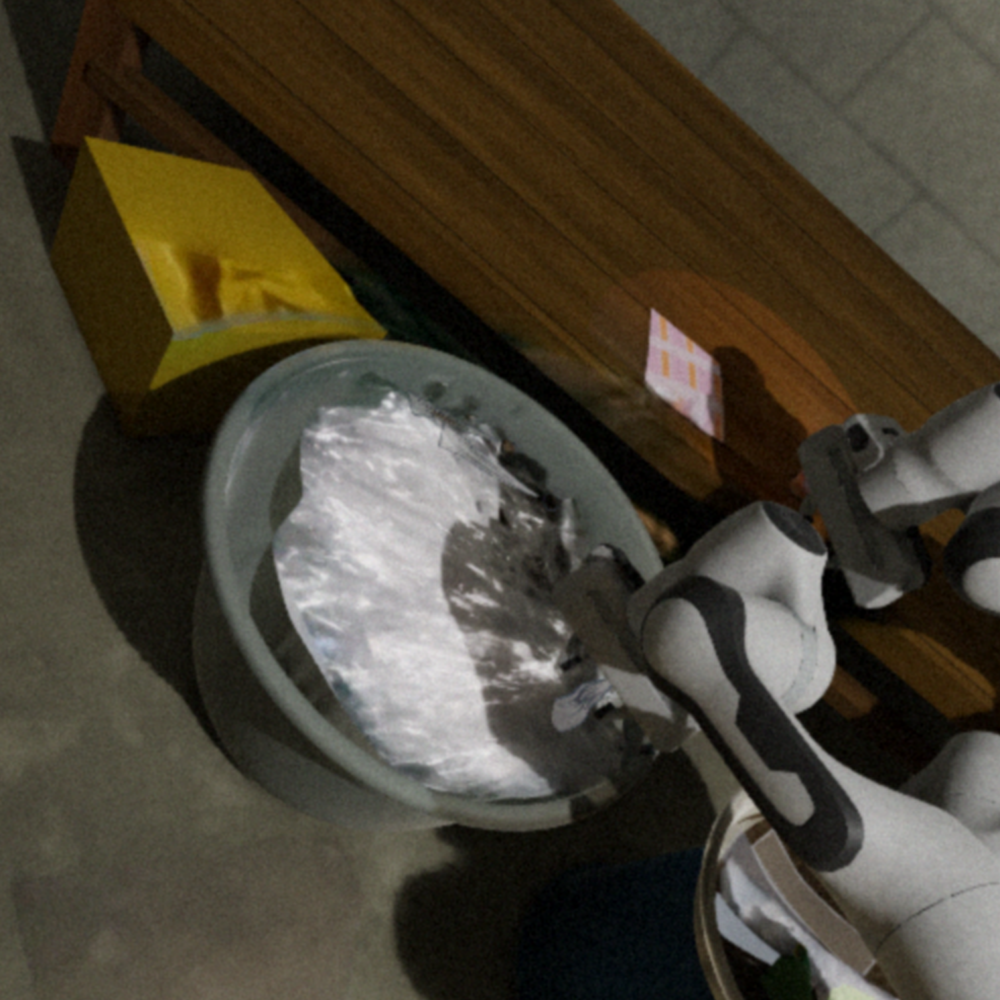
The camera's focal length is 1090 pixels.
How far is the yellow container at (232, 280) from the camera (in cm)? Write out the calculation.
Actual size ≈ 29.6 cm
Edge pixels: (77, 324), (281, 210)
Size in the image = √((281 − 77)² + (324 − 210)²) = 234 px
Depth = focal length × actual size / size in the image = 1090 × 29.6 / 234 = 137.9 cm
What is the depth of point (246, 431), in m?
1.120
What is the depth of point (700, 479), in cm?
136.8
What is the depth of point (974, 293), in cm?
187.8
